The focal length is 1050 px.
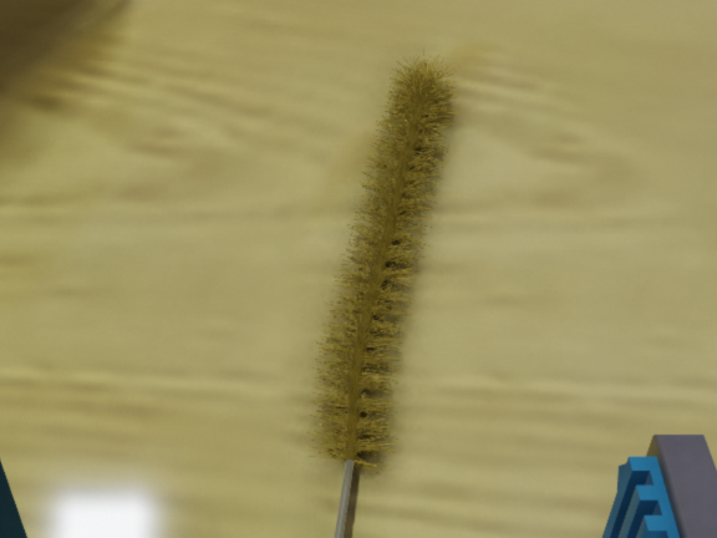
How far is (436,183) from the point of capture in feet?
0.818

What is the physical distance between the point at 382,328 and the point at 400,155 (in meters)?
0.044

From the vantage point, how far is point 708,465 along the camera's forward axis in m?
0.121

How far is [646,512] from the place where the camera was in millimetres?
120

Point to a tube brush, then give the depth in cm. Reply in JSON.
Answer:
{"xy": [420, 101], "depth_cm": 25.7}

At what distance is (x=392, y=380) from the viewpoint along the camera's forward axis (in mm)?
224

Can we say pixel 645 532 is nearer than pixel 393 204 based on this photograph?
Yes

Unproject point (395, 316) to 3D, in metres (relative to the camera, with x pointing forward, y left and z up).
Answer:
(0.232, -0.008, -0.011)

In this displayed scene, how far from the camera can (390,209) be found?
0.794 ft

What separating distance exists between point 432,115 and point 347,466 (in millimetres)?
90

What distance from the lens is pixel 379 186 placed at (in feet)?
0.792

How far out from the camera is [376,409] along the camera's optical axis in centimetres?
21.6

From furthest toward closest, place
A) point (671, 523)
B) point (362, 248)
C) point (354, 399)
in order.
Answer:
point (362, 248) → point (354, 399) → point (671, 523)

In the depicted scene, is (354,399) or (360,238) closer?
(354,399)

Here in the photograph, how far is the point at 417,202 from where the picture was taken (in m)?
0.239

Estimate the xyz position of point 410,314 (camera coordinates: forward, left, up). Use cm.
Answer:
(23.0, -1.1, -1.0)
